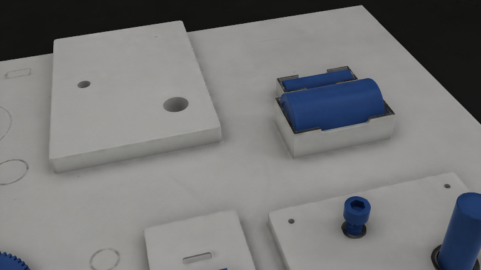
the small blue fastener at [359, 207] length:
2.0 cm
the large blue cylinder at [315, 113] length estimate:
5.9 cm
the large blue cylinder at [315, 113] breadth:
2.8 cm
the large blue cylinder at [315, 113] ↔ the small blue fastener at [359, 207] distance:
7.3 cm
the small blue fastener at [359, 207] real width:
1.2 cm
